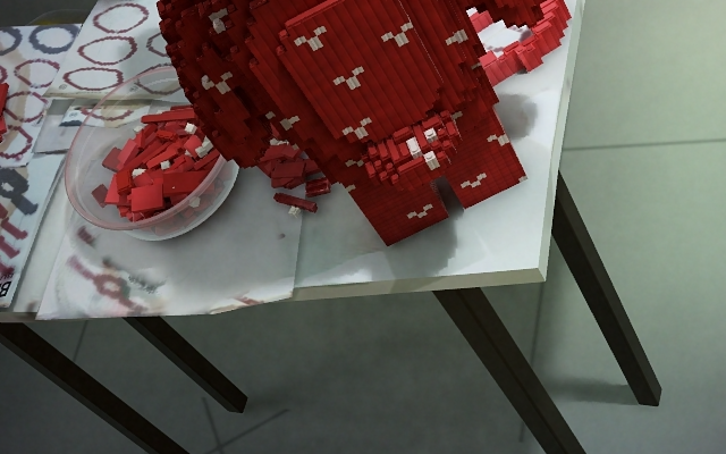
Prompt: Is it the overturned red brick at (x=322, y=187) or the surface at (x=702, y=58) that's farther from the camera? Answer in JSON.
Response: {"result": "surface at (x=702, y=58)"}

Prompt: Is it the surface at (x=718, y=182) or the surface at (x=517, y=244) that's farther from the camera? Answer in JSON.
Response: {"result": "surface at (x=718, y=182)"}

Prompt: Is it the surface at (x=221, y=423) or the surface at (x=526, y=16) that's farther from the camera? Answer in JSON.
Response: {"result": "surface at (x=221, y=423)"}

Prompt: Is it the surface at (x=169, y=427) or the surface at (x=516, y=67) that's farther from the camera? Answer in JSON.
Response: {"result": "surface at (x=169, y=427)"}

